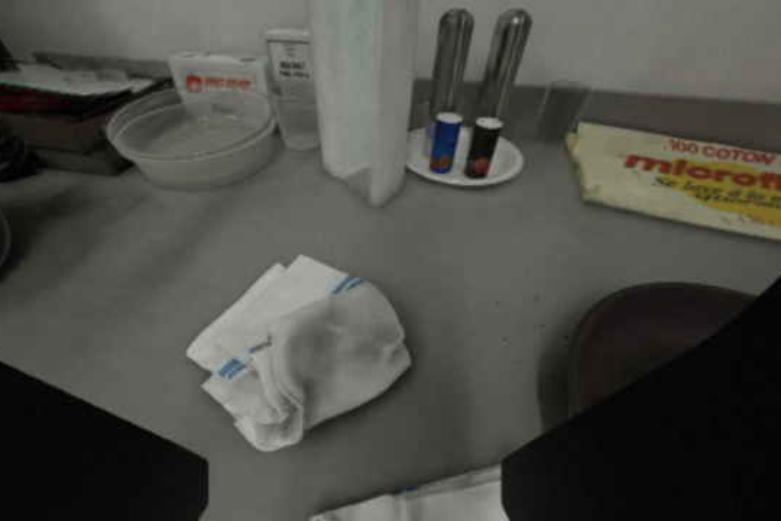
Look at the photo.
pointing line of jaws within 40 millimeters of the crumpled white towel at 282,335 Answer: no
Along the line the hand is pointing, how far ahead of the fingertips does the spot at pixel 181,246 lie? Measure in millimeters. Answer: 339
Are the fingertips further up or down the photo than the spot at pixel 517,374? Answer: down
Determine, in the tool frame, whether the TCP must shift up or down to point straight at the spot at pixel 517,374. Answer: down
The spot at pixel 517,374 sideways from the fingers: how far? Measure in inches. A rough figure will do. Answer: 6 to the right
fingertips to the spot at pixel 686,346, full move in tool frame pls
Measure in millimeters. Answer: 320 to the right, then 30 down, then 234 forward
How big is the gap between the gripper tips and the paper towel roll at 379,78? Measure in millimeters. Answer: 383
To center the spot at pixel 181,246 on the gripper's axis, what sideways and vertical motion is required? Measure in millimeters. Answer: 250 to the left, then 75 up
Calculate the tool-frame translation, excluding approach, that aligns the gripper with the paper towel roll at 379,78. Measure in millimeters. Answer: 13 to the right, then 263 up
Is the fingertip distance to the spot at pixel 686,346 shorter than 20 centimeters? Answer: no
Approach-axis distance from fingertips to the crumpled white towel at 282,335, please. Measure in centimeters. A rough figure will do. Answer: 14
